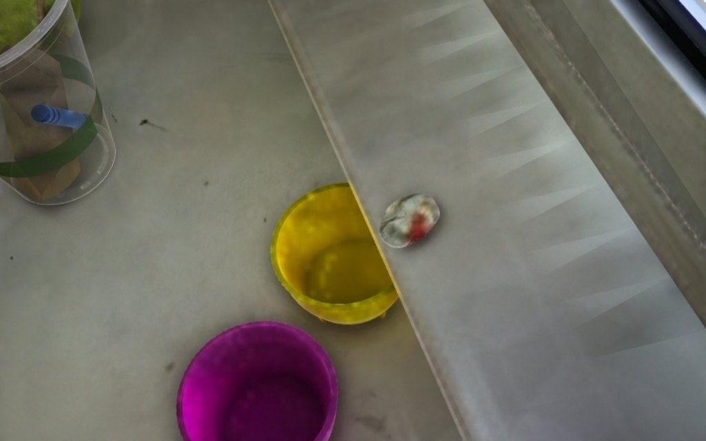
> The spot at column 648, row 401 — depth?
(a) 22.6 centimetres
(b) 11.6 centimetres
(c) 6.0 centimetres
(a)
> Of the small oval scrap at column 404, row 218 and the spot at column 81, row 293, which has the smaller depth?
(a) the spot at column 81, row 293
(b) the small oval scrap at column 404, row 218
(b)
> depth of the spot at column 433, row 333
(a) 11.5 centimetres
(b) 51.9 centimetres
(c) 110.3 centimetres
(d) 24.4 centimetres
(d)
